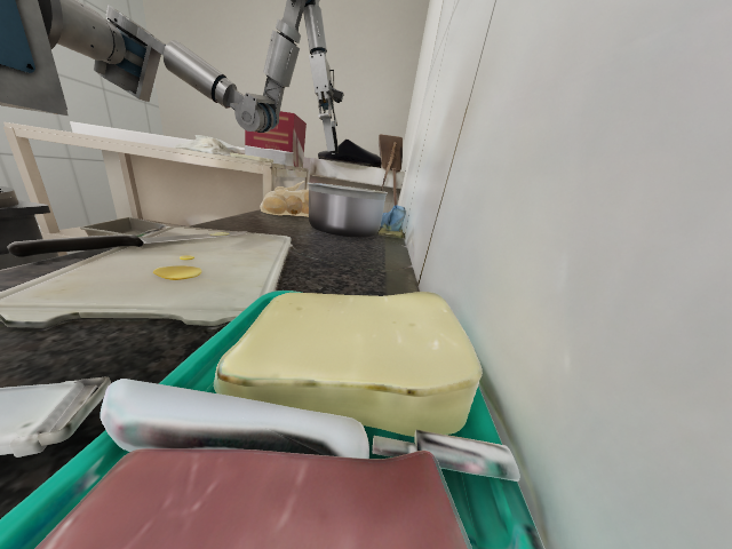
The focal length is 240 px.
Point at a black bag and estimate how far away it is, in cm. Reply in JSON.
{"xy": [350, 152], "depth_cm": 135.3}
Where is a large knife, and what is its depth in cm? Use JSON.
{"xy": [55, 245], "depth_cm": 33.6}
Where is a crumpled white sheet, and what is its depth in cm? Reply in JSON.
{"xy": [217, 145], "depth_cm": 105.6}
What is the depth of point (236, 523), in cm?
6.7
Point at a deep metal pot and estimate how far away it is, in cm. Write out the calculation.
Pixel: (351, 211)
Edges: (308, 206), (381, 215)
Apparent size = √((381 - 308)² + (215 - 206)²) = 74 px
Real size ≈ 22.2 cm
Distance from the camera = focal length · real size / apparent size = 240 · 22.2 / 74 = 72.0 cm
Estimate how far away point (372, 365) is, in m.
0.129
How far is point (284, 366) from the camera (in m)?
0.128
